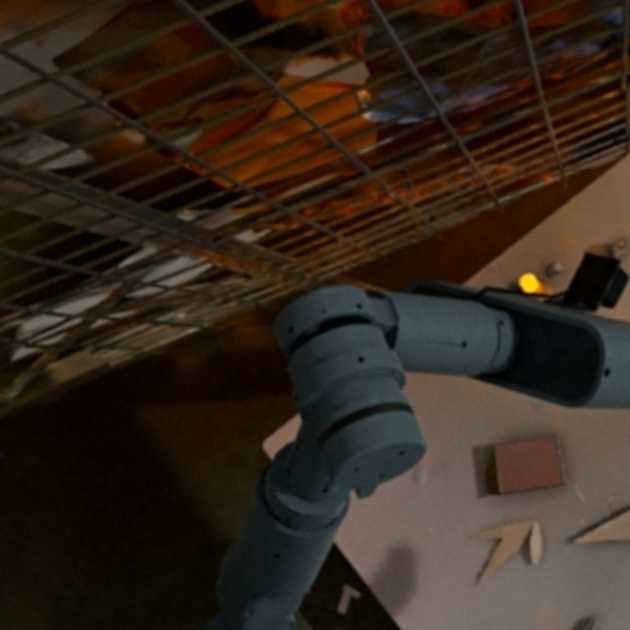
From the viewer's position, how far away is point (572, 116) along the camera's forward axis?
6.881ft

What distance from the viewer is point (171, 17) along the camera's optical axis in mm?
1480

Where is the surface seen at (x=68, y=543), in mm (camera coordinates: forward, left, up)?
(2173, 300, -279)

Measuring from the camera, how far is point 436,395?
1.37 meters

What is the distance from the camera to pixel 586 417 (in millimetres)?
1350

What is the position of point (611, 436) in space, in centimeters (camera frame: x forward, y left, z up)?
(134.5, -22.9, -9.4)

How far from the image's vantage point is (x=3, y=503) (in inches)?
86.28

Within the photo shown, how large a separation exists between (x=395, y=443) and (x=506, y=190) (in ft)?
2.45

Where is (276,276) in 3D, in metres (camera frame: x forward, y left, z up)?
(1.441, 0.031, 0.031)

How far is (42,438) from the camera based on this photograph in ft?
7.18

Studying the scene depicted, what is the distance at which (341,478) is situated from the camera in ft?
2.83

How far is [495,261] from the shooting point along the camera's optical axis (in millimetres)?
1371

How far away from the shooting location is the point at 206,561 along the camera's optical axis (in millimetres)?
2141
